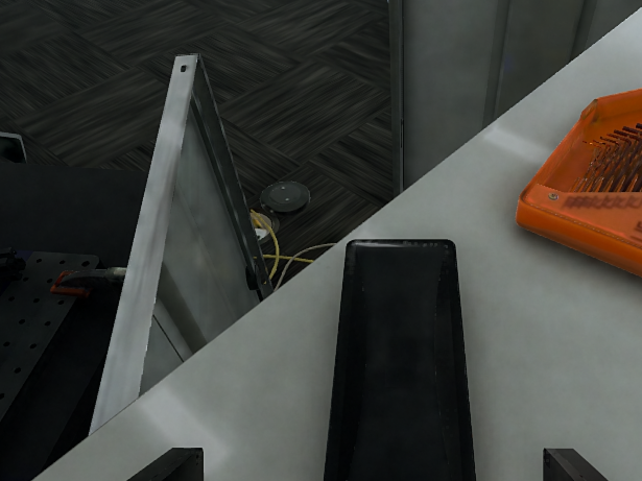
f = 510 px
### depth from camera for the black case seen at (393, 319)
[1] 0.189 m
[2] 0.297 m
[1] 0.189 m

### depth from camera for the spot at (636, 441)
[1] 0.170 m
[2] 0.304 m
[1] 0.170 m

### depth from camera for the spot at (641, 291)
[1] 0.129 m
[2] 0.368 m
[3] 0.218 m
[3] 0.218 m

